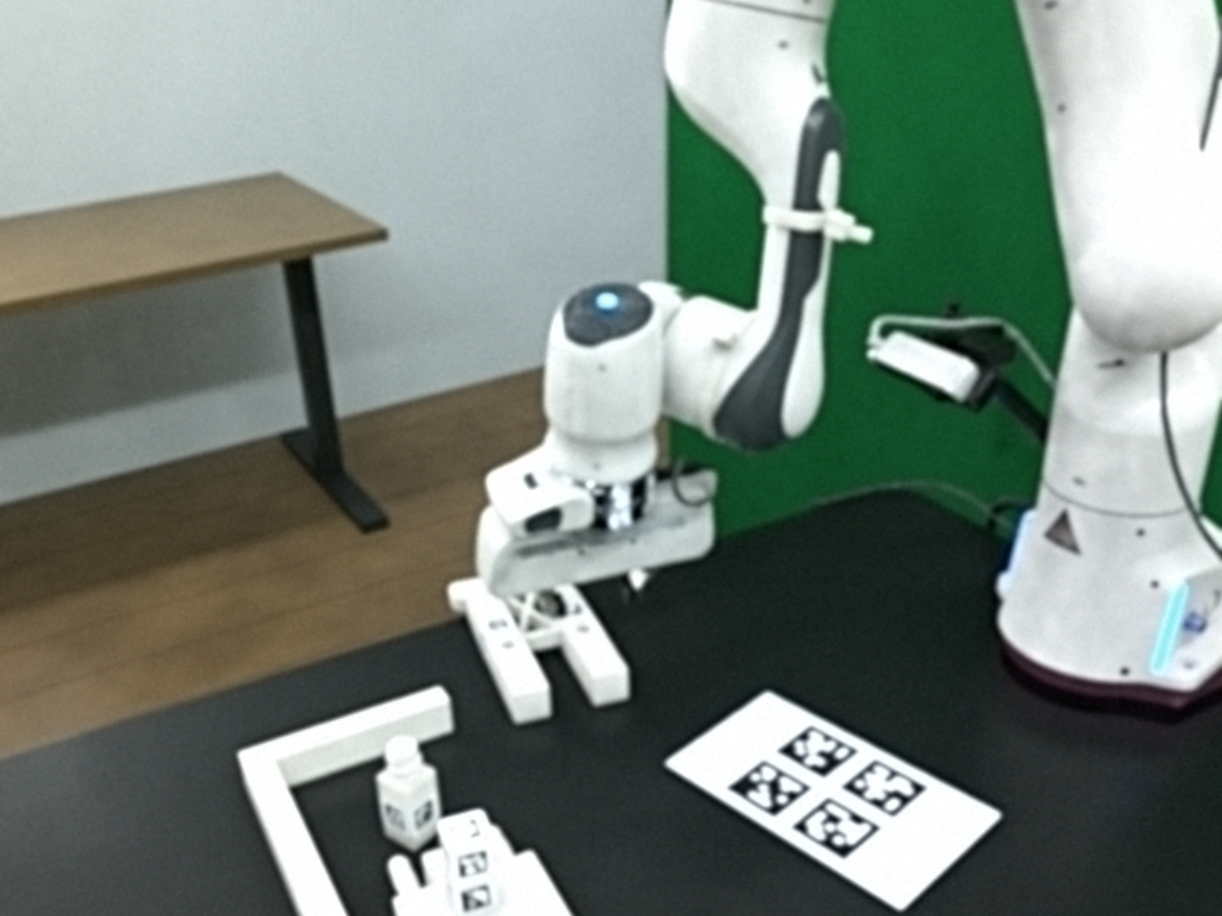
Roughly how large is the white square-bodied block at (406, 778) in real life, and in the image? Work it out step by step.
Physical span ≈ 8.5 cm
Edges: (401, 738), (415, 848)
Span in the image = √((415 − 401)² + (848 − 738)²) = 111 px
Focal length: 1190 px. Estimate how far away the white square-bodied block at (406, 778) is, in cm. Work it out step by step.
Distance = focal length × physical span / span in the image = 1190 × 8.5 / 111 = 91.1 cm
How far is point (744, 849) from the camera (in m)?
0.856
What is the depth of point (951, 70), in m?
1.598
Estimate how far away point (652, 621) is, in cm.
112.3
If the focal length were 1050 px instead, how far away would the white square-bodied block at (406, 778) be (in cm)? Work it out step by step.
Distance = focal length × physical span / span in the image = 1050 × 8.5 / 111 = 80.4 cm
